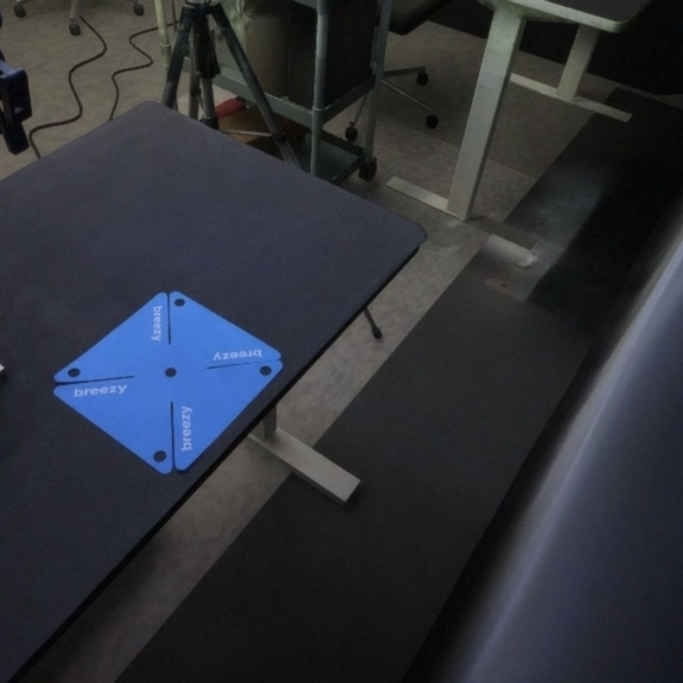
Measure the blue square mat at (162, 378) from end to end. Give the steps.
Actual span ≈ 20.8 cm
Edge pixels: (109, 435), (220, 316)
Span in pixels = √((220 - 109)² + (435 - 316)²) = 163 px
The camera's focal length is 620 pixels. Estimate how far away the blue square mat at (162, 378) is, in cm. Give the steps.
Depth = focal length × actual span / span in pixels = 620 × 20.8 / 163 = 79.1 cm
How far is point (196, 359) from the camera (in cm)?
77.3
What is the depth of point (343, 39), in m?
1.764
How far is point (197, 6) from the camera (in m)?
1.174
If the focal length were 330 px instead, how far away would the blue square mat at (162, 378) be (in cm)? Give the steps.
Depth = focal length × actual span / span in pixels = 330 × 20.8 / 163 = 42.1 cm
